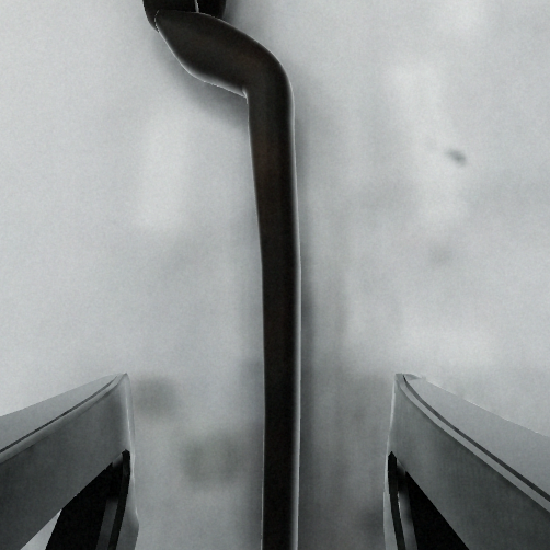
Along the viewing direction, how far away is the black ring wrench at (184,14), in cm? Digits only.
11.7
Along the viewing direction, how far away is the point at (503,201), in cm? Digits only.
13.1
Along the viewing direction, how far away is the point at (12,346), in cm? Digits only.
12.8
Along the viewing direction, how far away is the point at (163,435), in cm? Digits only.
12.5
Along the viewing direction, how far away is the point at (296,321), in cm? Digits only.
11.2
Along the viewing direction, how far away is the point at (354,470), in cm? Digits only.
12.4
